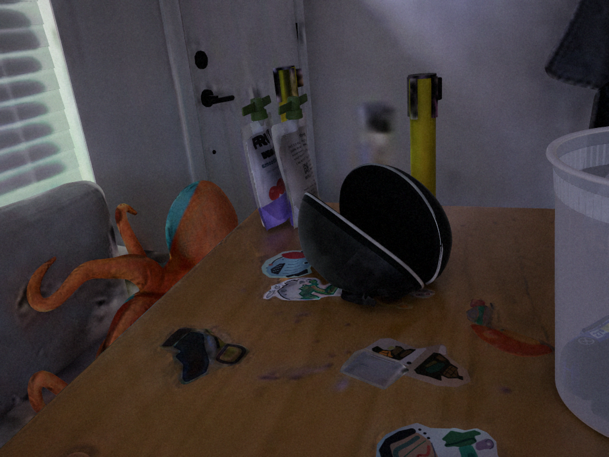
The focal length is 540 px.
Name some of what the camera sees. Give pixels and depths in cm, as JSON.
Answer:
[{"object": "black case", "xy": [415, 244], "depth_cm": 46.6}]

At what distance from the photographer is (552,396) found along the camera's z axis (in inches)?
11.94

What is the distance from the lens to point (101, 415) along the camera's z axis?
32.1cm

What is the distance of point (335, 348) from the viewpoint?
362 millimetres

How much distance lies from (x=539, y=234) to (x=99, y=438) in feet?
1.32

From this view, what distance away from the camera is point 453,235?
51.3 centimetres

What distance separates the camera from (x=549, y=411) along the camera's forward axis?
293 mm

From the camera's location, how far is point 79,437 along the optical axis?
305mm

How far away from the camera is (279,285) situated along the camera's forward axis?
0.45m

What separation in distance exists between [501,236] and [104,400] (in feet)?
1.19

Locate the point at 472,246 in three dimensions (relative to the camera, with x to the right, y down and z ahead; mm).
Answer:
(152, 16, 488)

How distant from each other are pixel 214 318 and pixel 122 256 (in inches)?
31.73

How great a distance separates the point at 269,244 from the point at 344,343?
0.604ft

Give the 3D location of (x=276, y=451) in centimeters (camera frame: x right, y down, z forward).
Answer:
(-1.5, 11.7, 28.3)

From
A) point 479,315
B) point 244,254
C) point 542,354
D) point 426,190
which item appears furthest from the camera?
point 244,254

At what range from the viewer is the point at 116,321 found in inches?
41.85

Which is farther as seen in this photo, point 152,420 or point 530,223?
point 530,223

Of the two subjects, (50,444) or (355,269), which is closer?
(50,444)
